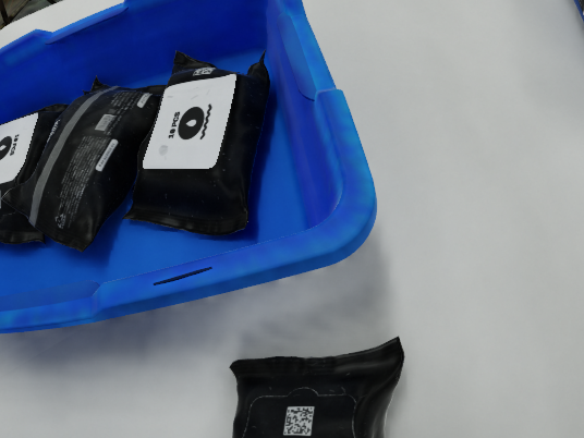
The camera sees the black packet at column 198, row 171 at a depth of 22 centimetres.
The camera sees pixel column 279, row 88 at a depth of 26 centimetres.
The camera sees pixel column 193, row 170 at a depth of 22 centimetres.
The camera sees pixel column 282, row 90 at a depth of 25 centimetres.
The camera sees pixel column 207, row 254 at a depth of 22 centimetres.
